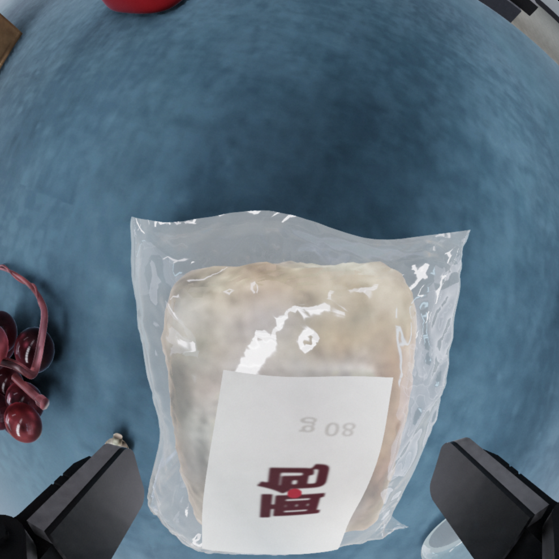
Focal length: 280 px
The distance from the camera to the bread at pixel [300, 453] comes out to fifty-six millimetres.
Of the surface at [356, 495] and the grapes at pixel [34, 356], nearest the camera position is the surface at [356, 495].
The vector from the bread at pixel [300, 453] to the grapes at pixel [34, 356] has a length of one hundred thirteen millimetres.
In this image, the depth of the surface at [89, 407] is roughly one hundred six millimetres.
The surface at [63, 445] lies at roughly one hundred six millimetres from the camera.
